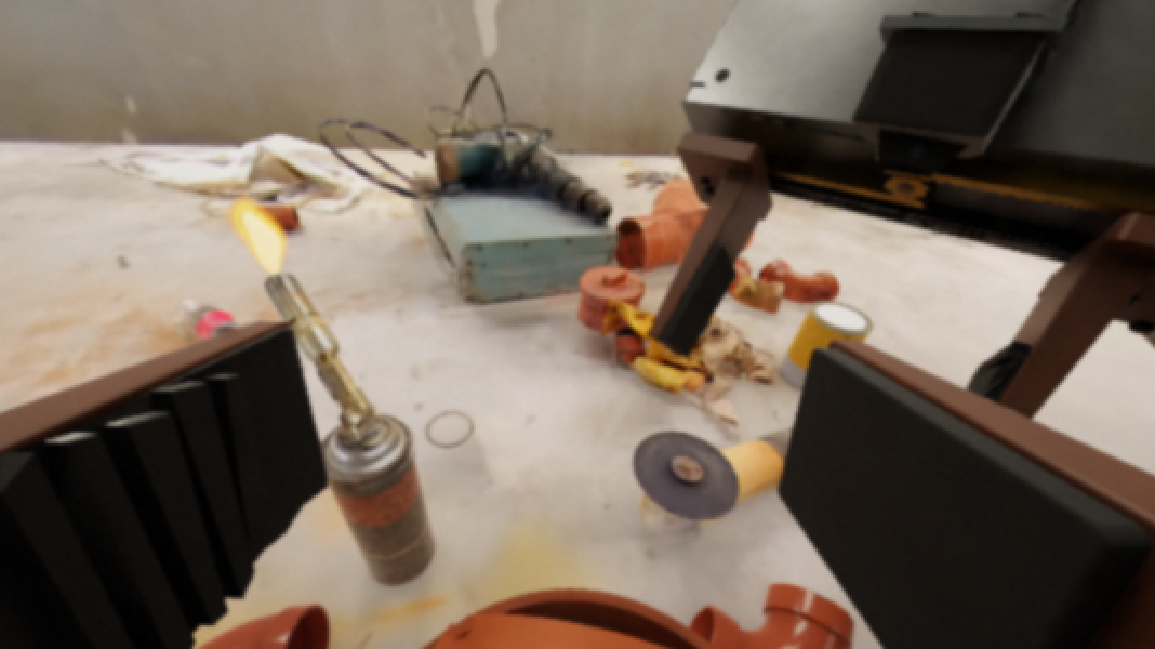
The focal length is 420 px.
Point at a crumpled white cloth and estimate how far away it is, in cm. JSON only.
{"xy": [293, 180], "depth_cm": 110.6}
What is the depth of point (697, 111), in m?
0.144
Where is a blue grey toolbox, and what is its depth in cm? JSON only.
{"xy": [546, 249], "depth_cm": 77.1}
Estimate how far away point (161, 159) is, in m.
1.188
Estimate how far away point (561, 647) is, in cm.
9.5
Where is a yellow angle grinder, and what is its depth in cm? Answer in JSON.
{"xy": [686, 487], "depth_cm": 40.3}
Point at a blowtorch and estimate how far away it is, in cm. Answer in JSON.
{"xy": [381, 531], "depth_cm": 34.2}
